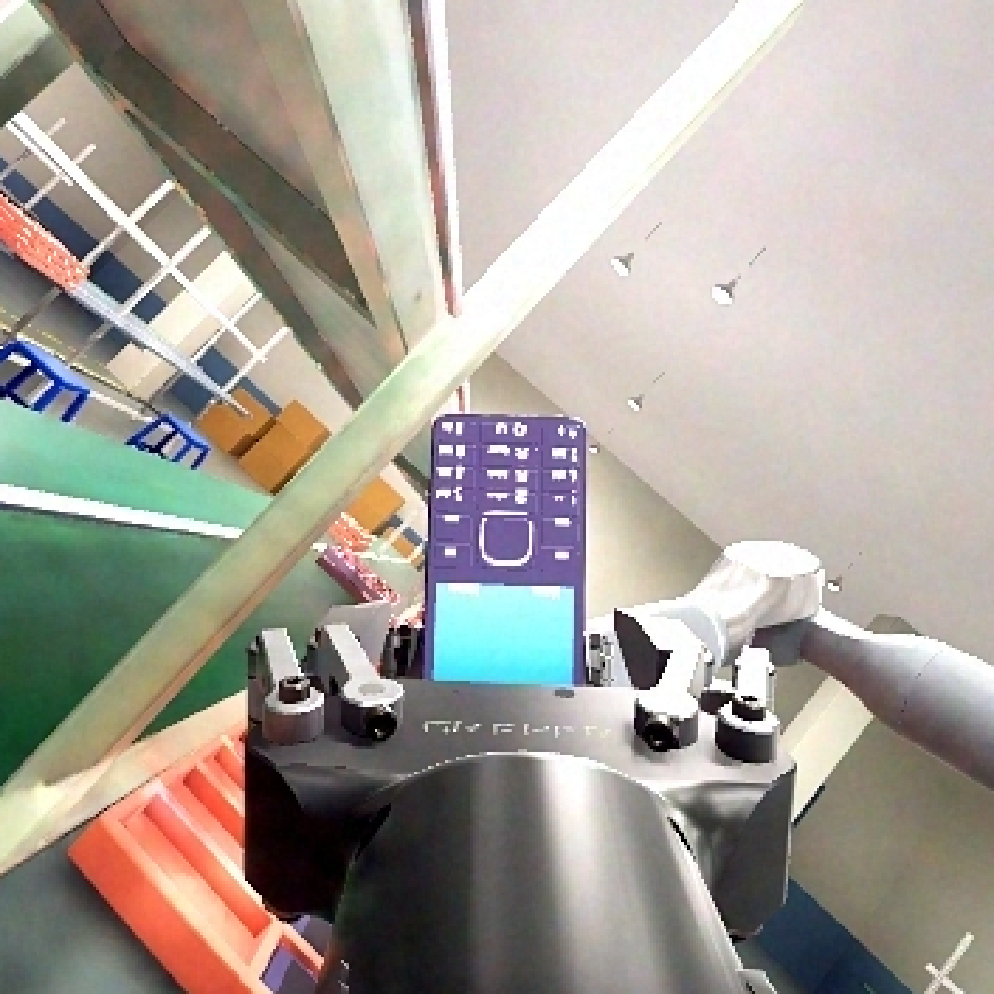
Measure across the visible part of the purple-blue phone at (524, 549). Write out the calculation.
True span ≈ 5.5 cm
Opposite edges: (425, 545), (585, 552)
Apparent span = √((585 - 425)² + (552 - 545)²) = 160 px
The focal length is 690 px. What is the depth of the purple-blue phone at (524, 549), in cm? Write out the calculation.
Distance = focal length × true span / apparent span = 690 × 5.5 / 160 = 23.7 cm
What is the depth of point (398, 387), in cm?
48.6
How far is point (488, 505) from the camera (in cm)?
23.7
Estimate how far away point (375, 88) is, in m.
0.245
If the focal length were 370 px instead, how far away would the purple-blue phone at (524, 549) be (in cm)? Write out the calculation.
Distance = focal length × true span / apparent span = 370 × 5.5 / 160 = 12.7 cm
